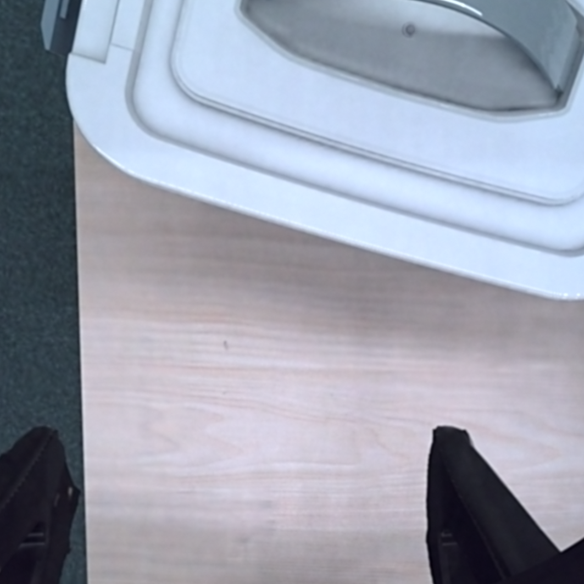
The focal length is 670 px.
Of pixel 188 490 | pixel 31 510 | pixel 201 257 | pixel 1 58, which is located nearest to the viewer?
pixel 31 510

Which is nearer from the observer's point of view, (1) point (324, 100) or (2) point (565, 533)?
(1) point (324, 100)

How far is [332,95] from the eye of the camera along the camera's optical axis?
0.25m

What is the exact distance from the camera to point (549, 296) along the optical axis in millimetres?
266

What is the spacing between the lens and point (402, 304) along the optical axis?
1.326 feet

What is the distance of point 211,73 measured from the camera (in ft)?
0.82

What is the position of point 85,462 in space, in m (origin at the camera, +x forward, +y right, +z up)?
(0.423, -0.132, -0.109)

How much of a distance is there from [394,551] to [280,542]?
0.07 m

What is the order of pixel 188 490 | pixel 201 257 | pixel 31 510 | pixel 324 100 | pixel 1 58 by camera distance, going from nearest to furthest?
pixel 31 510, pixel 324 100, pixel 201 257, pixel 188 490, pixel 1 58

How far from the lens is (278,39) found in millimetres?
256

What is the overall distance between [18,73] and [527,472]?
87.1 cm

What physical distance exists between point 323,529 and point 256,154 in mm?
271

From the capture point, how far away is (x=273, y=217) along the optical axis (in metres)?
0.26

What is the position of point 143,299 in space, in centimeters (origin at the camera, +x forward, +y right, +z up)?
(40.4, -9.0, -0.4)

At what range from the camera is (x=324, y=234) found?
0.26 m

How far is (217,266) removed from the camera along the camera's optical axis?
1.314ft

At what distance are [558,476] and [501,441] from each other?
1.76 inches

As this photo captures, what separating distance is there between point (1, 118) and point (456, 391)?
2.698 feet

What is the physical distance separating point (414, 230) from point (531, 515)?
0.856 feet

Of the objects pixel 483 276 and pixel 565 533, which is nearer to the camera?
pixel 483 276

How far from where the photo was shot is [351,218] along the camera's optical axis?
0.852 feet

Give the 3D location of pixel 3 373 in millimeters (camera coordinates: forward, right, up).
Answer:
(1037, -450, -127)
